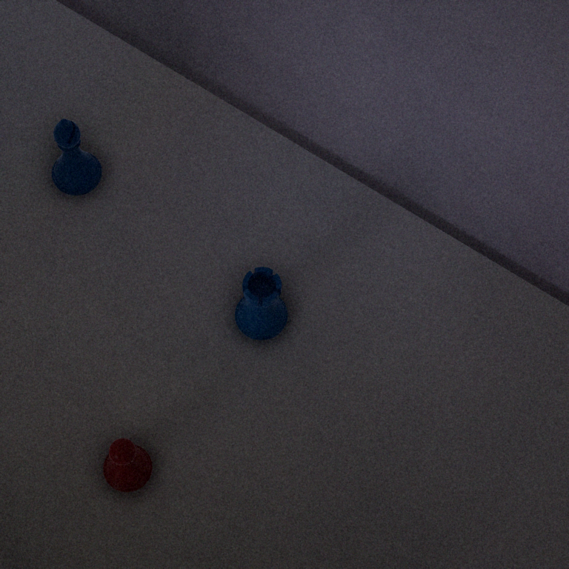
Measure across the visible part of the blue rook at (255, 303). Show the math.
True size: about 1.5 cm
Endpoints: (238, 303), (284, 303)
Size in the image = 284 - 238 = 46 px
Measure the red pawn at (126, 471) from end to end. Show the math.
True size: about 1.5 cm
Endpoints: (119, 491), (136, 445)
Size in the image = sqrt((136 - 119)^2 + (491 - 445)^2) = 49 px
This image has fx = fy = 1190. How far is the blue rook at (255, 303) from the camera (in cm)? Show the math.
Depth = focal length * true size / size in the image = 1190 * 1.5 / 46 = 38.8 cm
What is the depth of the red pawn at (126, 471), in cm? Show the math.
Depth = focal length * true size / size in the image = 1190 * 1.5 / 49 = 36.4 cm
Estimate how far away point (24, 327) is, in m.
0.383
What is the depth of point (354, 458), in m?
0.368
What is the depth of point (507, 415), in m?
0.375
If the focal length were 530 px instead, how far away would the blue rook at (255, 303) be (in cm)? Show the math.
Depth = focal length * true size / size in the image = 530 * 1.5 / 46 = 17.3 cm
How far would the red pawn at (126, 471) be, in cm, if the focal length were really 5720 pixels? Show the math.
Depth = focal length * true size / size in the image = 5720 * 1.5 / 49 = 175.1 cm
